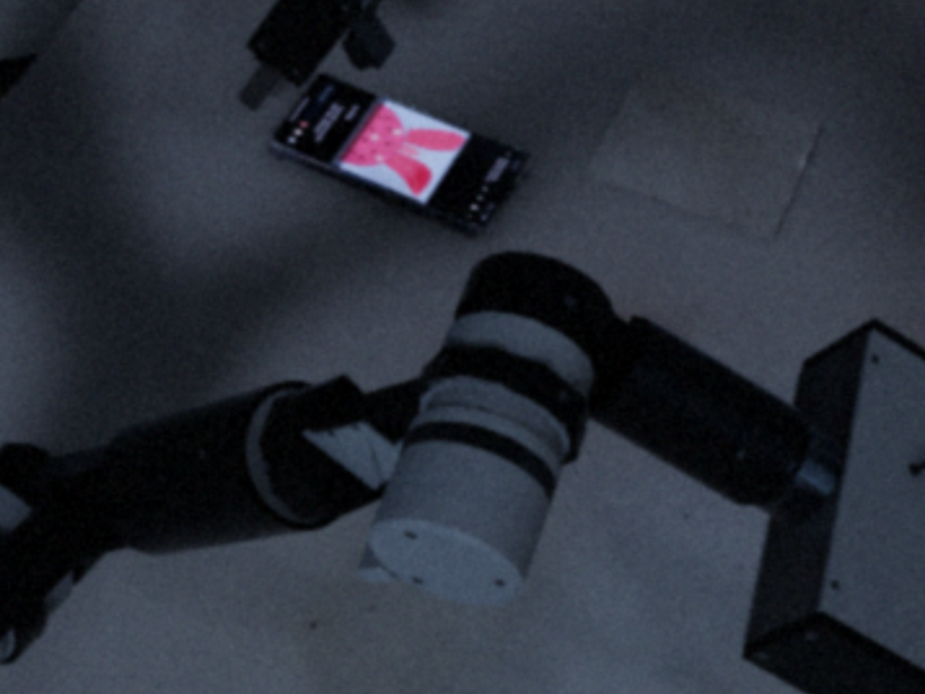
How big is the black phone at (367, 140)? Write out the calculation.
Real size ≈ 16.8 cm
Edges: (290, 108), (510, 200)
Size in the image = √((510 - 290)² + (200 - 108)²) = 238 px
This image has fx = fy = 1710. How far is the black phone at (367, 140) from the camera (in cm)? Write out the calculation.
Depth = focal length · real size / size in the image = 1710 · 16.8 / 238 = 120.7 cm
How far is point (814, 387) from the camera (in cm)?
68.8
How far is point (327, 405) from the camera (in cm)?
66.7
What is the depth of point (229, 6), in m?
1.262
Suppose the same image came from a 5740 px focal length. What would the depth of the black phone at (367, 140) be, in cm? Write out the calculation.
Depth = focal length · real size / size in the image = 5740 · 16.8 / 238 = 405.2 cm
